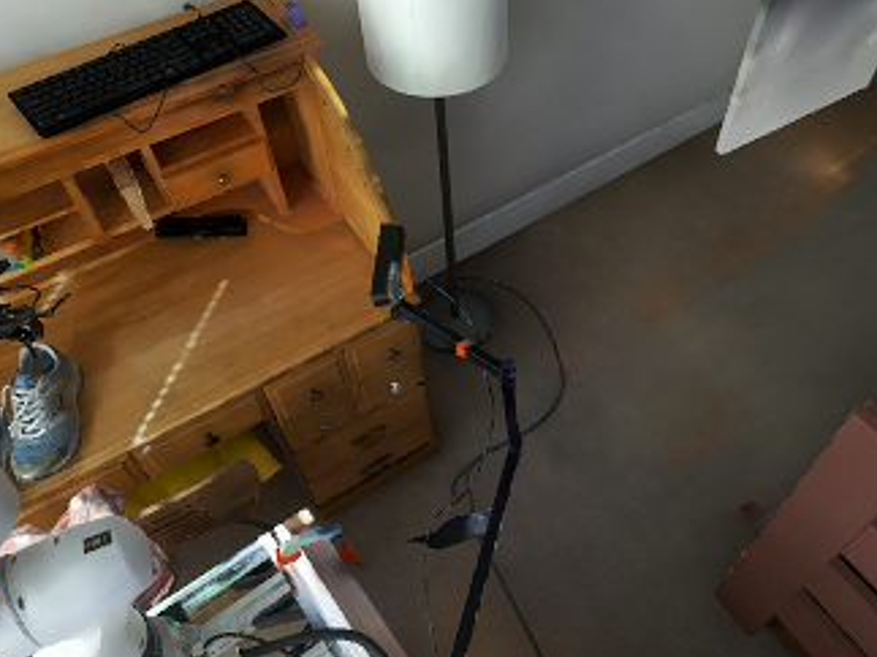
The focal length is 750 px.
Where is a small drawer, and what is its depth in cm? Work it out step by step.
Pixel: (218, 175)
Edges: (168, 193), (268, 153)
Apparent span = √((268 - 168)² + (193 - 153)²) = 108 px
Real span ≈ 20.8 cm
Distance from the camera = focal length × real span / apparent span = 750 × 20.8 / 108 = 144.4 cm
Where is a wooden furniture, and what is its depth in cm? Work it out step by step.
Pixel: (338, 449)
Edges: (304, 479), (428, 412)
Apparent span = √((428 - 304)² + (479 - 412)²) = 141 px
Real span ≈ 34.9 cm
Distance from the camera = focal length × real span / apparent span = 750 × 34.9 / 141 = 185.6 cm
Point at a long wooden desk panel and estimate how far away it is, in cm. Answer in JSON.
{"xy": [52, 161], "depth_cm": 125.4}
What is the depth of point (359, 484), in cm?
201.5
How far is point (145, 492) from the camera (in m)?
1.568
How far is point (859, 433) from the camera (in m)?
1.172
